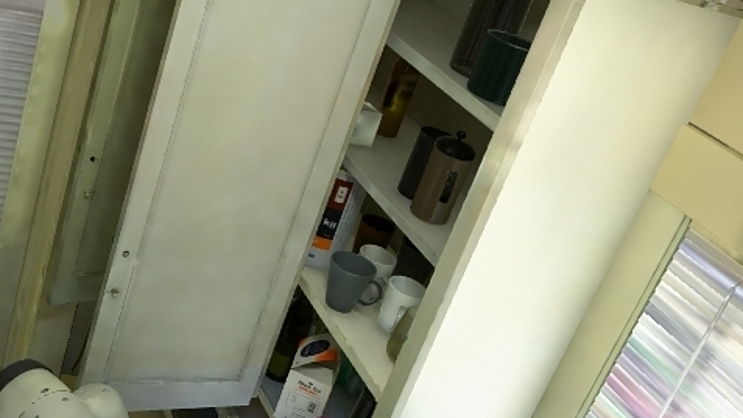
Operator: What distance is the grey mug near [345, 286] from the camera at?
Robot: The camera's distance to the grey mug near [345, 286] comes out to 1.83 metres.
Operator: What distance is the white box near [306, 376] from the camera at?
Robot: The camera's distance to the white box near [306, 376] comes out to 1.95 metres.
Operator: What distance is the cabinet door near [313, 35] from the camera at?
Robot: The camera's distance to the cabinet door near [313, 35] comes out to 1.64 metres.
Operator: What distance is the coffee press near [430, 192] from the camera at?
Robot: The camera's distance to the coffee press near [430, 192] comes out to 1.64 metres.
